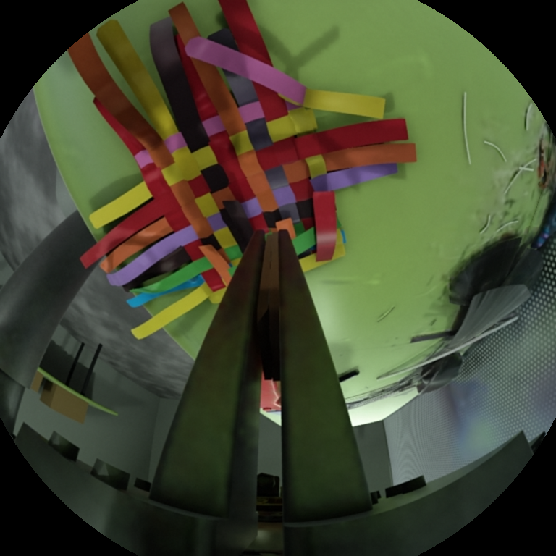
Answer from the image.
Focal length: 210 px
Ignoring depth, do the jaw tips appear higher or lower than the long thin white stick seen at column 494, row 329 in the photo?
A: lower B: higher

B: higher

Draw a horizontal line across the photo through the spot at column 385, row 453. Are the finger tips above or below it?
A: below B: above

B: above

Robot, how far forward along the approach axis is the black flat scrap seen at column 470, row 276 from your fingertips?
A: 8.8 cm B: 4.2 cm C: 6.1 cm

A: 8.8 cm

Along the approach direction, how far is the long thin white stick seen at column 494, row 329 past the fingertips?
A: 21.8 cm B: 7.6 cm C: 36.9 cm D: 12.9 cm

B: 7.6 cm

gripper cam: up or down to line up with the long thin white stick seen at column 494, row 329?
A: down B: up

A: down

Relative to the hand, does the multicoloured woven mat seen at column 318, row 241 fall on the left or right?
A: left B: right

B: right

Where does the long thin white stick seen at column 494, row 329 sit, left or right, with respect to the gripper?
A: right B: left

A: right

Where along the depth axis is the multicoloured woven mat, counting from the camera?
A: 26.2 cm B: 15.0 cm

B: 15.0 cm

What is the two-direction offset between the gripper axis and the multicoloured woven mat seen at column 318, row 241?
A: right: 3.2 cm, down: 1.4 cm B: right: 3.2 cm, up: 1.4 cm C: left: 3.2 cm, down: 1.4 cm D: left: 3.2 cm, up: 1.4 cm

A: right: 3.2 cm, down: 1.4 cm

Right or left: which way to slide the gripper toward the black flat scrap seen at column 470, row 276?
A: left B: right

B: right

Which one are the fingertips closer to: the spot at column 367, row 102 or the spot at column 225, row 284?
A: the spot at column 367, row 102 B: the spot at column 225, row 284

A: the spot at column 367, row 102

